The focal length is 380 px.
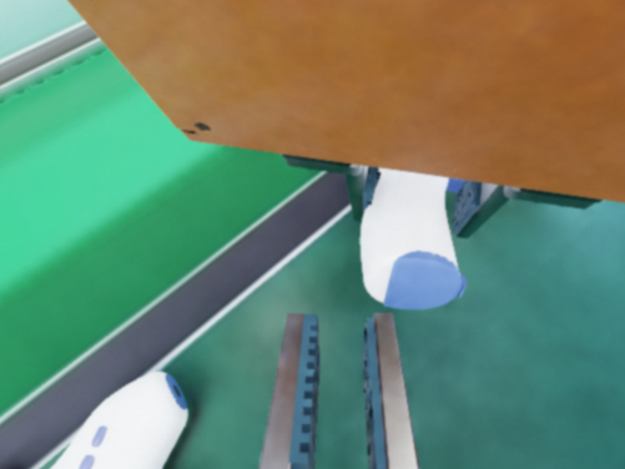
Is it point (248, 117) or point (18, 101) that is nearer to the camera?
point (248, 117)

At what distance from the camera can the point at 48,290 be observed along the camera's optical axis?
31.3 cm

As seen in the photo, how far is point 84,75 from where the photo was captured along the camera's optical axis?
42.7 centimetres

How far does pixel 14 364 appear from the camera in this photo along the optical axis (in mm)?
289

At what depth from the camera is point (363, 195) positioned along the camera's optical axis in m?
0.16

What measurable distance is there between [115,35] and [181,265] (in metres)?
0.25

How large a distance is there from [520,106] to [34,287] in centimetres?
35.7

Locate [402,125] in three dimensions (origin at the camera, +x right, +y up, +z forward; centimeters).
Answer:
(2.1, 2.6, 8.8)

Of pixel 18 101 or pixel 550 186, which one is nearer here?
pixel 550 186

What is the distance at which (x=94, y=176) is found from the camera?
36.0 cm

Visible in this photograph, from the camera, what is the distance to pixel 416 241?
14.5 cm

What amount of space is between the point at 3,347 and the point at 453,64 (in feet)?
1.16

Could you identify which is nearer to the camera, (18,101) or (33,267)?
(33,267)

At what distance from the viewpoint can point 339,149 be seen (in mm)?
106

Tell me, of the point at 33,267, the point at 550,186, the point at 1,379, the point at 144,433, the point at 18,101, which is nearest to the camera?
the point at 550,186

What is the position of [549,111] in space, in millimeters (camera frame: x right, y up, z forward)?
(47, 25, 71)

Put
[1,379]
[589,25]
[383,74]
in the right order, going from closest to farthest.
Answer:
[589,25] → [383,74] → [1,379]

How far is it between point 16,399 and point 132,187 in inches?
6.76

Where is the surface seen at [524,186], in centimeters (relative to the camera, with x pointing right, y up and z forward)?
(6.0, 1.4, 10.2)

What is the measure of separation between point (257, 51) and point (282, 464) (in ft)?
0.28

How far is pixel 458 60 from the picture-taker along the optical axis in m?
0.07

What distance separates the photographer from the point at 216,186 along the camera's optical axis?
0.34m

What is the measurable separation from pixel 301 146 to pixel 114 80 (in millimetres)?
398
